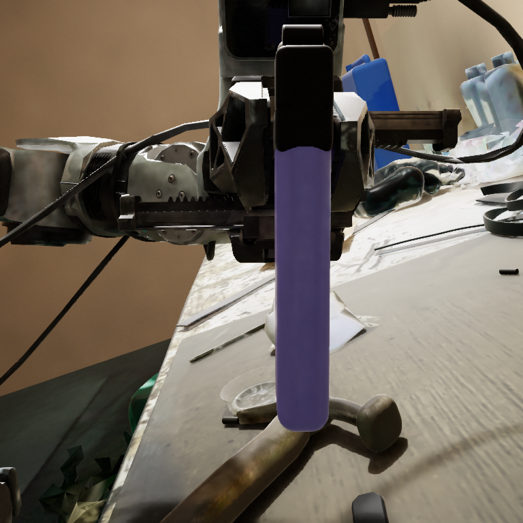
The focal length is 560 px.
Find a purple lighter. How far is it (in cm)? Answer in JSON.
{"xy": [308, 69], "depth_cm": 10.6}
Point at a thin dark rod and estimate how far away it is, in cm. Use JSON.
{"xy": [205, 354], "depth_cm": 58.7}
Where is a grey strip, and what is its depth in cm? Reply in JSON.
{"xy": [224, 302], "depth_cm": 85.8}
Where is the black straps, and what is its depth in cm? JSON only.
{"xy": [492, 225], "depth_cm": 65.7}
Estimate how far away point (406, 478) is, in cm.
28.7
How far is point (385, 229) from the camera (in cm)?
100.6
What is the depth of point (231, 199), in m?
0.190
